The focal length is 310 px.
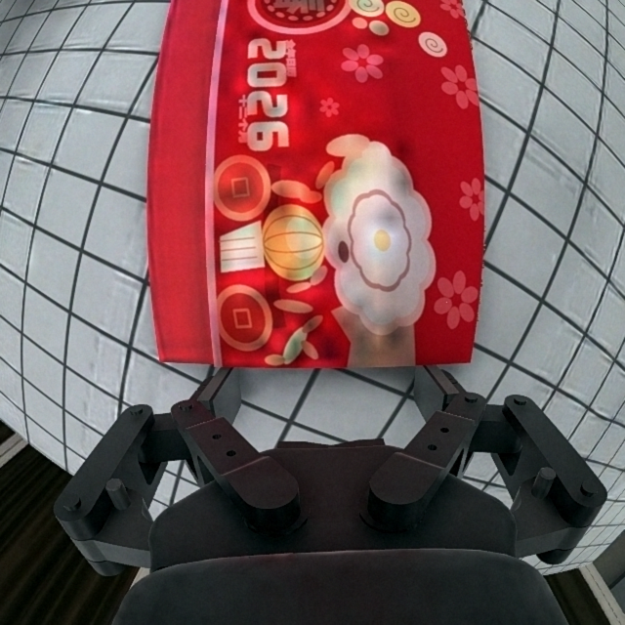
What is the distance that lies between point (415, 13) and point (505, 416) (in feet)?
0.578

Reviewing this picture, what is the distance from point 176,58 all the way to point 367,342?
0.527 ft

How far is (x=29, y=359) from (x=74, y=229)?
104 millimetres

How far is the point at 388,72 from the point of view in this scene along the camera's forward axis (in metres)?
0.102

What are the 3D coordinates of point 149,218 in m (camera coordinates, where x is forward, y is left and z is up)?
(0.123, 0.073, 0.042)

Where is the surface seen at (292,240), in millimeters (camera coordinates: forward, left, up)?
(121, 8, 28)

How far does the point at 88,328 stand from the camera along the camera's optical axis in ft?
0.476

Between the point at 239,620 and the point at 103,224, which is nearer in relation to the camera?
the point at 239,620

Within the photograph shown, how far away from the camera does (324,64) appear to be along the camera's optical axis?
10.2 centimetres

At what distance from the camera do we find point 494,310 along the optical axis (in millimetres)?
136

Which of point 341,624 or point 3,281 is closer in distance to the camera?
point 341,624

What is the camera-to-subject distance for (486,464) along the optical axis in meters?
0.159

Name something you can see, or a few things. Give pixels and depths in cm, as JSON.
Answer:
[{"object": "red calendar", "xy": [302, 227], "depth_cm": 12.0}]

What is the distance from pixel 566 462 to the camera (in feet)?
0.189

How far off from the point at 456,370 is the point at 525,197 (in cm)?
9.4

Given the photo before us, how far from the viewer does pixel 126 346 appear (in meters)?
0.147

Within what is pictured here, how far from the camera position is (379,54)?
0.328ft
